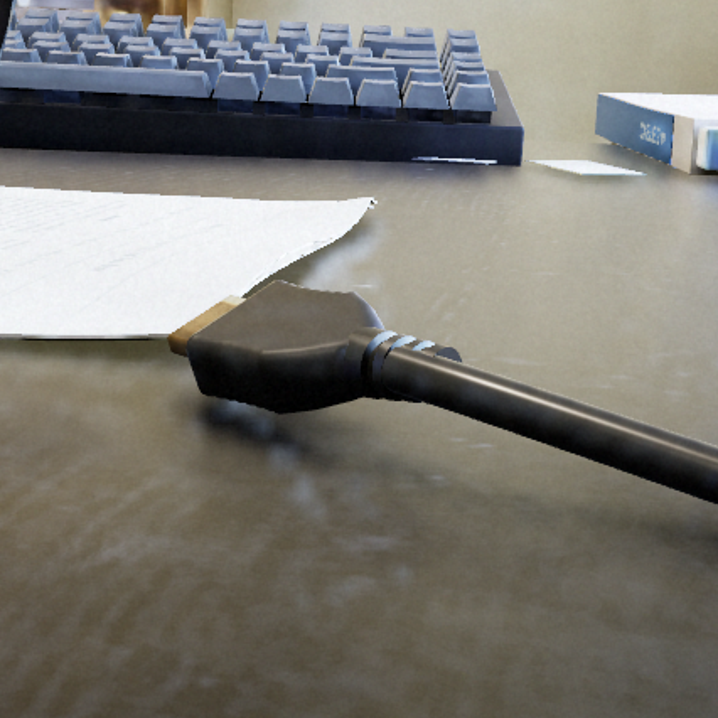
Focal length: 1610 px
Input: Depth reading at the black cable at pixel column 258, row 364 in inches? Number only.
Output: 8.5
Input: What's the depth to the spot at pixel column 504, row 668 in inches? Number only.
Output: 5.4
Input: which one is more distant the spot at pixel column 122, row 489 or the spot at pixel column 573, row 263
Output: spot at pixel column 573, row 263
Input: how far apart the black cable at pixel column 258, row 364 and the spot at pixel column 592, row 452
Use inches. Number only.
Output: 2.0
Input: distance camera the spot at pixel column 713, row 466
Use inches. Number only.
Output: 7.1
